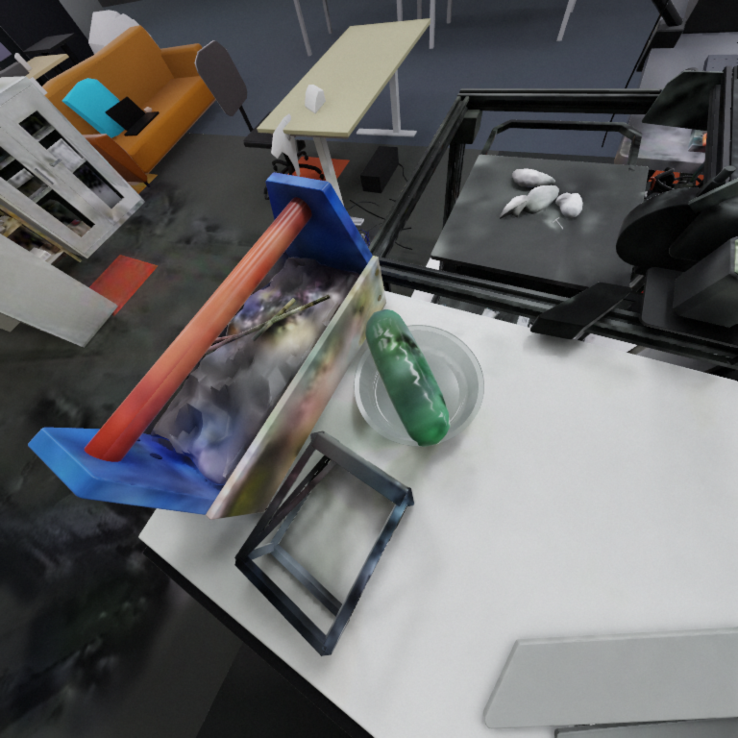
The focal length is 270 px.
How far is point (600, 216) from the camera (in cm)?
35.9
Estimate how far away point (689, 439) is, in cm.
20.6
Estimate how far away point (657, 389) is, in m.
0.224
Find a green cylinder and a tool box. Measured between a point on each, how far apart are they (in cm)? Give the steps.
Green cylinder: at (412, 361), depth ≈ 21.0 cm
Tool box: at (271, 324), depth ≈ 23.5 cm
Gap in the image plane ≈ 12.4 cm
Depth gap = 23.5 - 21.0 = 2.5 cm
Total distance = √(gap in the image plane² + depth gap²) = √(12.4² + 2.5²) = 12.6 cm
